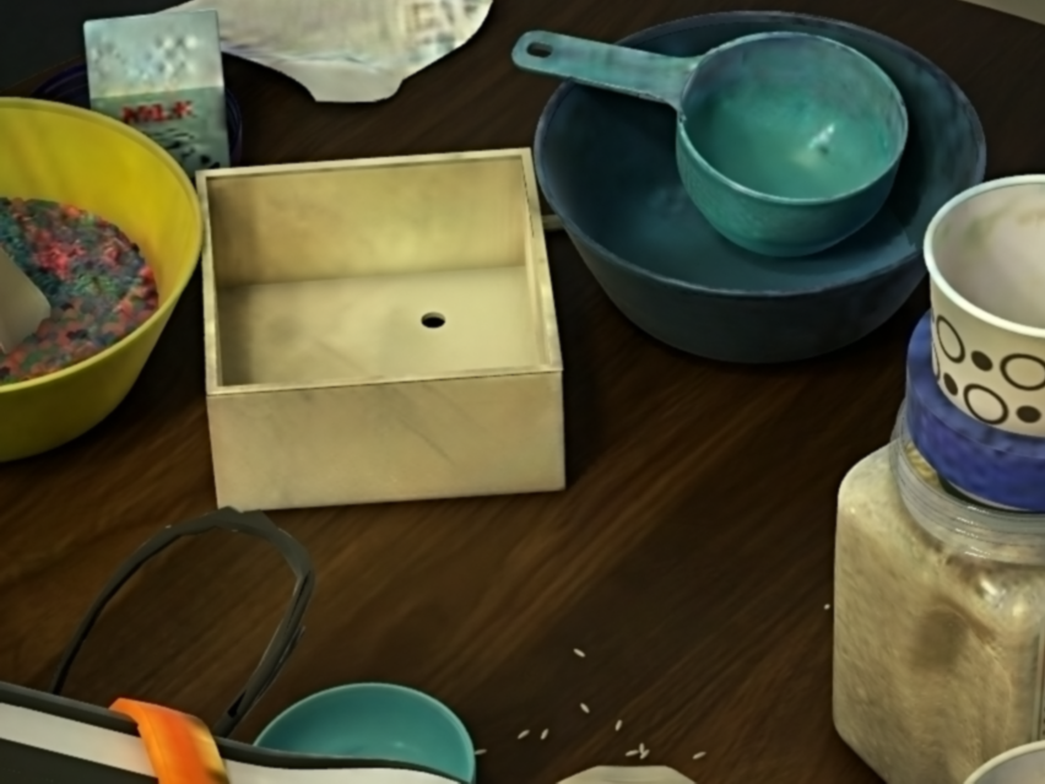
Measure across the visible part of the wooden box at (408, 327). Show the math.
Real size ≈ 13.2 cm
Opposite edges: (204, 341), (556, 318)
Size in pixels = sqrt((556 - 204)^2 + (341 - 318)^2) = 353 px
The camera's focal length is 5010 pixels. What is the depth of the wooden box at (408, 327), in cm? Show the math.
Distance = focal length * real size / size in pixels = 5010 * 13.2 / 353 = 187.3 cm
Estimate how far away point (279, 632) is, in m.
1.31
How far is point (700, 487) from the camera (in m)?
1.90
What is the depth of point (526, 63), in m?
1.98
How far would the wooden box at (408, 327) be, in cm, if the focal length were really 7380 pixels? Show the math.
Distance = focal length * real size / size in pixels = 7380 * 13.2 / 353 = 276.0 cm
